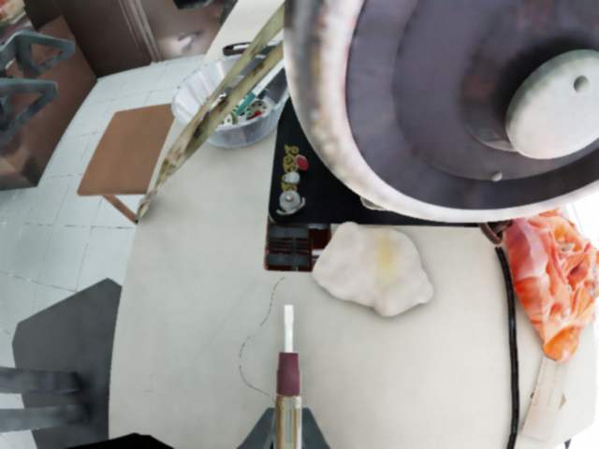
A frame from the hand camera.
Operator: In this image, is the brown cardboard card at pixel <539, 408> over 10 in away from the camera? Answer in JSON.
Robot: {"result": false}
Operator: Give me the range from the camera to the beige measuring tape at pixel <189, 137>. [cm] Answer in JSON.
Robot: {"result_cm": 12.9}
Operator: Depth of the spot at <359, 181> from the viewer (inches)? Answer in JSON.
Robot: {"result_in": 3.0}
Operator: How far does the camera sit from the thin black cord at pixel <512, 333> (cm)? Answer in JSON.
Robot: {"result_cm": 14.6}
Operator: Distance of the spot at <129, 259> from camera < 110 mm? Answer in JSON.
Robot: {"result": false}
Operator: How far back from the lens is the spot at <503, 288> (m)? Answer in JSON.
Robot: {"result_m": 0.164}
